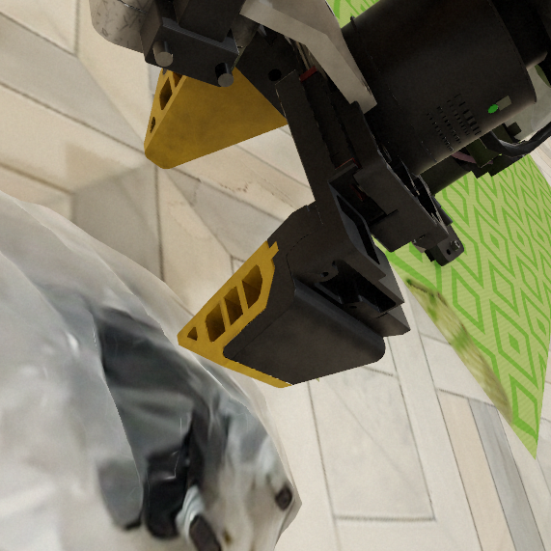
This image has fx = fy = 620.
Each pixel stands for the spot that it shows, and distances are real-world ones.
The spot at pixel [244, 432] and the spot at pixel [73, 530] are 101 mm apart.
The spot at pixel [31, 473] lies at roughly 226 mm from the camera.
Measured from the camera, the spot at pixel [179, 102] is 261 mm away.
